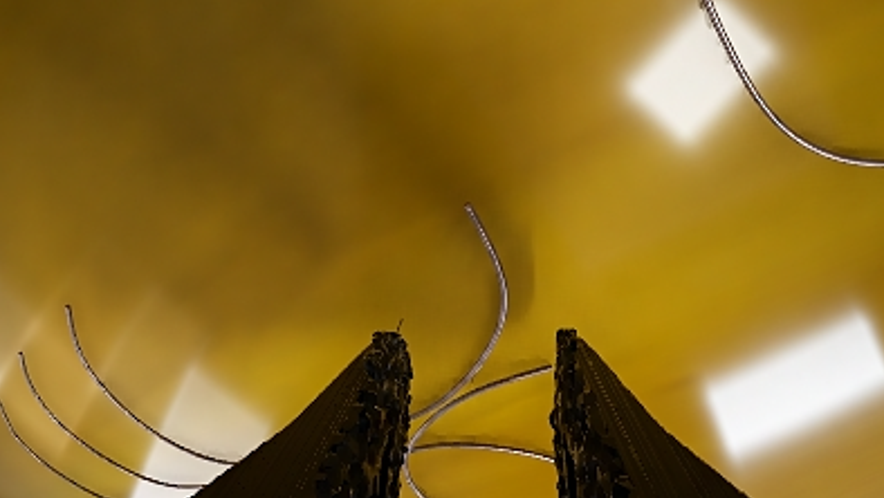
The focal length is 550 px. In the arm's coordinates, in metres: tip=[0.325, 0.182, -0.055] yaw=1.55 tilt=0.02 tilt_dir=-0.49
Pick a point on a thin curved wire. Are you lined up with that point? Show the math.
Thin curved wire: at (838, 158)
Going straight down, the gripper lands at: (482, 298)
Gap right in the image: about 0.067 m
Gap up in the image: about 0.038 m
Image right, in the arm's axes = (cos(yaw), sin(yaw)) = (cos(1.55), sin(1.55)) = (0.021, 1.000)
Image up, in the arm's axes = (-sin(yaw), cos(yaw)) = (-1.000, 0.021)
Move = gap right * image right + gap up * image up = 0.067 * (0.021, 1.000) + 0.038 * (-1.000, 0.021) = (-0.037, 0.068) m
Goal = tip + move = (0.325, 0.182) + (-0.037, 0.068) = (0.288, 0.250) m
Length of the move = sqrt((-0.037)^2 + 0.068^2) = 0.077 m
Lined up (within 0.02 m)? 0.077 >= 0.02, so no
